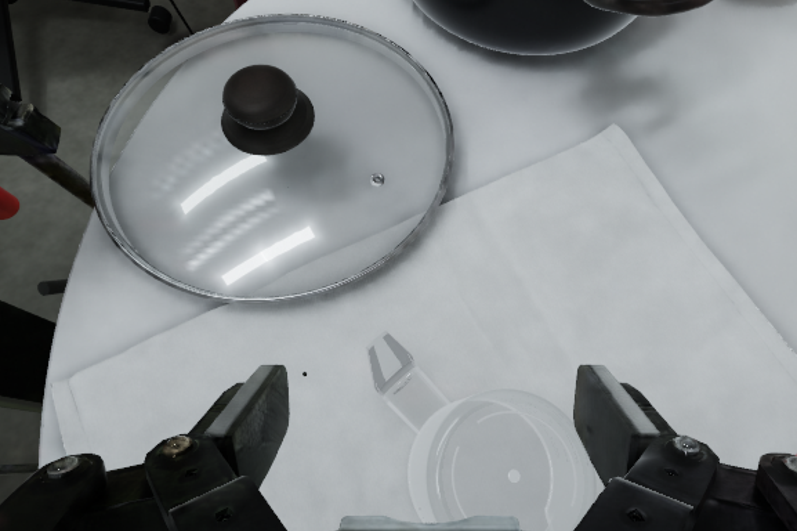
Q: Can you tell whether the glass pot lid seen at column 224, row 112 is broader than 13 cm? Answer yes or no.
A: yes
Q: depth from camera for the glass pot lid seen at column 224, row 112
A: I'd estimate 30.3 cm.
